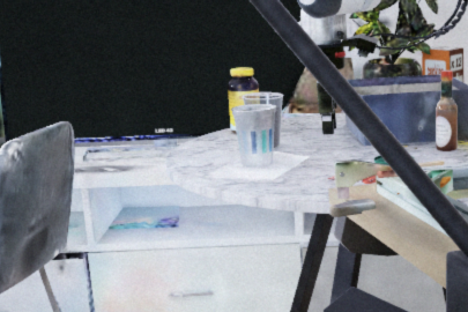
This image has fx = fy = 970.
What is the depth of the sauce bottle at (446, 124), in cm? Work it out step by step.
Real size ~ 15.5 cm
Endpoints: (446, 80), (446, 151)
Size in pixels = 151 - 80 = 71 px
Depth = focal length * real size / size in pixels = 970 * 15.5 / 71 = 211.8 cm
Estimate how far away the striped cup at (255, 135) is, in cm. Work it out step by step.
Real size ~ 7.7 cm
Endpoints: (236, 135), (273, 135)
Size in pixels = 273 - 236 = 37 px
Depth = focal length * real size / size in pixels = 970 * 7.7 / 37 = 201.9 cm
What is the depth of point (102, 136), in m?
2.908
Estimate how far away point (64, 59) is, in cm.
285.3
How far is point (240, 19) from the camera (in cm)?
286.7
